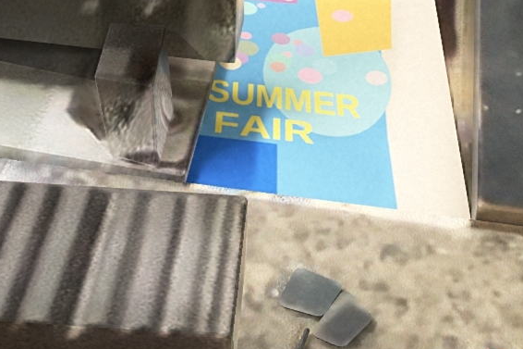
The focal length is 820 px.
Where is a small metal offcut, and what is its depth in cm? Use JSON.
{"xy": [306, 296], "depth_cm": 35.5}
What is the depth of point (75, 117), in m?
0.441
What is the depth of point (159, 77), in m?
0.404
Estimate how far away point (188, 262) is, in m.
0.271
